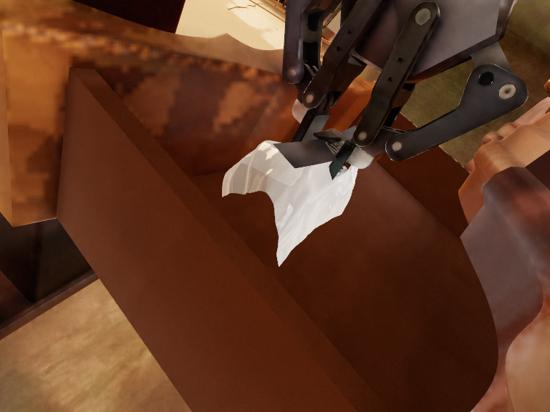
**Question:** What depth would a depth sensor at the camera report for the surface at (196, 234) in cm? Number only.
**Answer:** 8.0

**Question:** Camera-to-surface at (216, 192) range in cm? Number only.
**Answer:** 19.7

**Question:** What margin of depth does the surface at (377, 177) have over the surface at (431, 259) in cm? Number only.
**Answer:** 8.0

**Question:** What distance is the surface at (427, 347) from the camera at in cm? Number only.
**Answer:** 20.7

